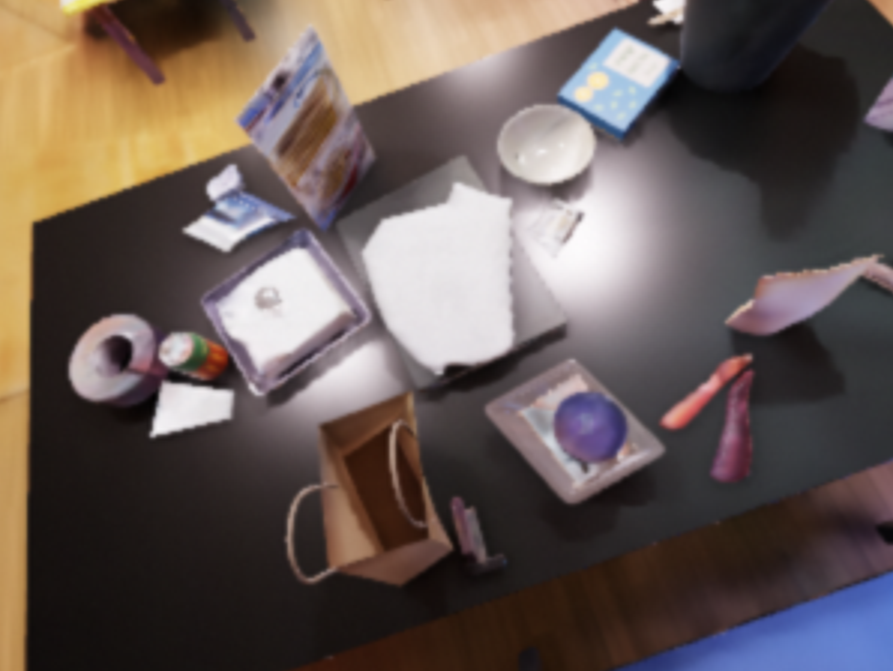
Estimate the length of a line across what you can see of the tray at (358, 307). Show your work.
Real size ≈ 23.4 cm
Edges: (227, 350), (340, 272)
Size in pixels = √((340 − 227)² + (350 − 272)²) = 137 px
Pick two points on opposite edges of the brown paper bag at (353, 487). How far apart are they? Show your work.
Real size ≈ 20.2 cm
Edges: (336, 419), (377, 580)
Size in pixels = √((377 − 336)² + (580 − 419)²) = 166 px
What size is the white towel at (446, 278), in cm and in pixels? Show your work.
Real size ≈ 23.8 cm
Edges: (369, 280), (512, 277)
Size in pixels = √((512 − 369)² + (280 − 277)²) = 143 px
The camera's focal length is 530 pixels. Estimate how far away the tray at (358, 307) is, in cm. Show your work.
Distance from the camera = focal length × real size ÷ size in pixels = 530 × 23.4 ÷ 137 = 90.5 cm
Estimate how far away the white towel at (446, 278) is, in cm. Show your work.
Distance from the camera = focal length × real size ÷ size in pixels = 530 × 23.8 ÷ 143 = 88.2 cm
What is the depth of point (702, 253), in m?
0.892
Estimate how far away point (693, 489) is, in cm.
76.2
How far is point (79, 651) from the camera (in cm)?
80.1
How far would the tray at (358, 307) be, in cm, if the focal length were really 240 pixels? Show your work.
Distance from the camera = focal length × real size ÷ size in pixels = 240 × 23.4 ÷ 137 = 41.0 cm
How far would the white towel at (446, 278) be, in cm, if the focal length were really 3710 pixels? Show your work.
Distance from the camera = focal length × real size ÷ size in pixels = 3710 × 23.8 ÷ 143 = 617.5 cm
